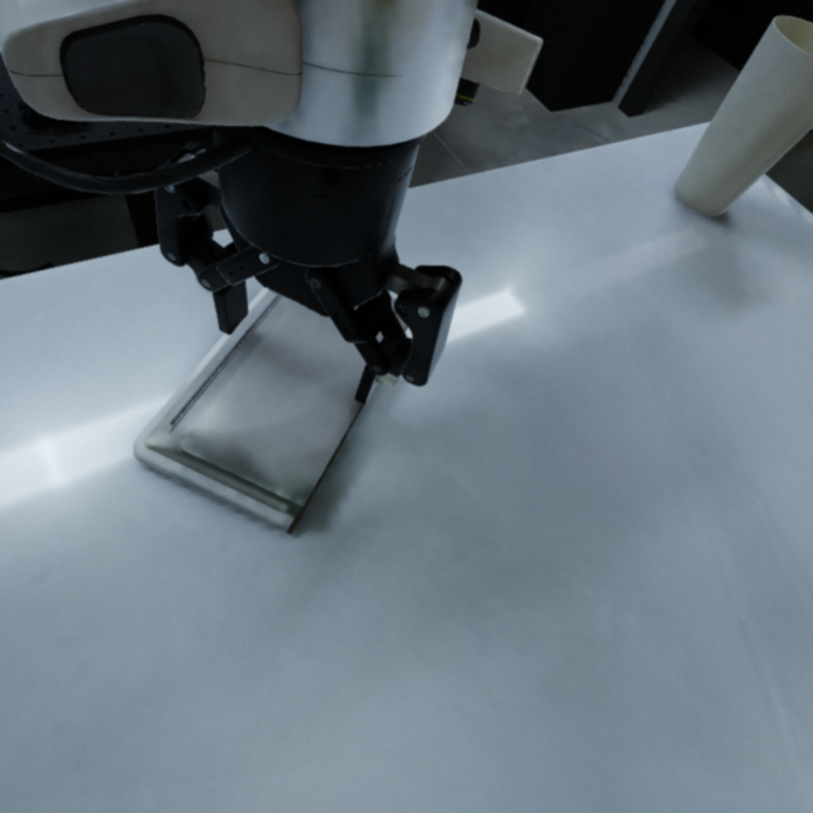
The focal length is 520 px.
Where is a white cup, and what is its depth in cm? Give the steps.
Location: (763, 138)
Endpoints: (724, 99), (795, 142)
Apparent span = √((795 - 724)² + (142 - 99)²) = 83 px
True span ≈ 7.3 cm
Distance = focal length · true span / apparent span = 520 · 7.3 / 83 = 45.7 cm
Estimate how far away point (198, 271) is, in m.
0.274
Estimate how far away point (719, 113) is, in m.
0.482
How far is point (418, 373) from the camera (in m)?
0.256
